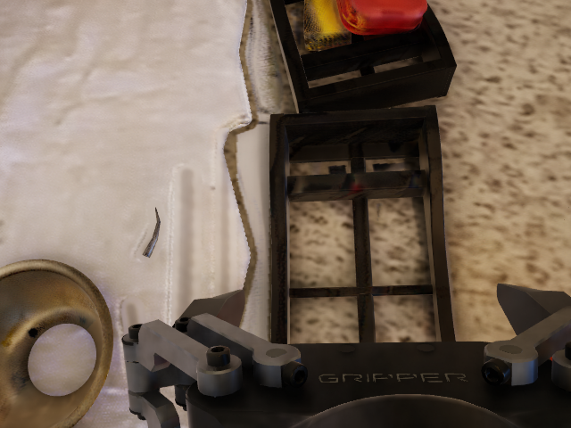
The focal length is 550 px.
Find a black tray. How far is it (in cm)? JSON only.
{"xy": [393, 130], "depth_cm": 28.8}
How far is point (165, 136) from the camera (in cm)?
31.3
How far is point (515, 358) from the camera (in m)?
0.12
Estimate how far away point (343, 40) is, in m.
0.32
